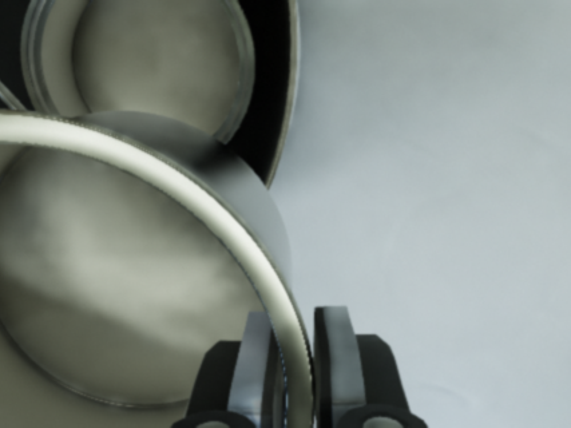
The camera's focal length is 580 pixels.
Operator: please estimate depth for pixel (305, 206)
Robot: 0.302 m from the camera.
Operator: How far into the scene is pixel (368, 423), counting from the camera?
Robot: 0.075 m, roughly.
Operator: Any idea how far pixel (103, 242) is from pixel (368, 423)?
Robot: Approximately 0.108 m.
